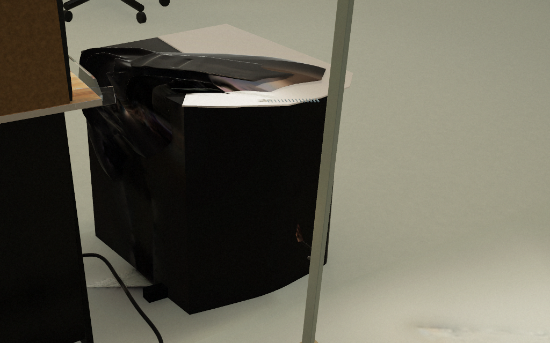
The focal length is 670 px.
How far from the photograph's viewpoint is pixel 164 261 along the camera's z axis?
148.1 centimetres

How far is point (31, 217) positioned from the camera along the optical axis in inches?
45.31

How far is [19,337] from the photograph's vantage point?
1.240 meters

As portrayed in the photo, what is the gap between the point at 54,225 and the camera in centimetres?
118.3

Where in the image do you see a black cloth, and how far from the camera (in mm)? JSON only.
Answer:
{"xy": [140, 94], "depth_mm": 1305}

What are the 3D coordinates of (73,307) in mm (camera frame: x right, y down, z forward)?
(-383, 259, 1282)

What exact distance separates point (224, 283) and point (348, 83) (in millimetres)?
510

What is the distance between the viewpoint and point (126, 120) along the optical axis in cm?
137.5

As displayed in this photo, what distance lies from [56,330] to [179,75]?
1.786ft

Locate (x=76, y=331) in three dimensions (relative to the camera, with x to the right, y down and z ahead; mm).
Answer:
(-386, 312, 1310)

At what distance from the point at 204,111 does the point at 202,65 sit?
112 millimetres

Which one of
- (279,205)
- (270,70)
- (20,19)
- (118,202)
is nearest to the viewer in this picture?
(20,19)

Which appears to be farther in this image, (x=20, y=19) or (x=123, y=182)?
(x=123, y=182)

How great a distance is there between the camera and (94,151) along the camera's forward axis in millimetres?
1583

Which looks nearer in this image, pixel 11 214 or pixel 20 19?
pixel 20 19

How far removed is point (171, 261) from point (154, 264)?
76 mm

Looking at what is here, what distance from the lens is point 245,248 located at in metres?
1.463

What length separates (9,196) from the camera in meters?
1.112
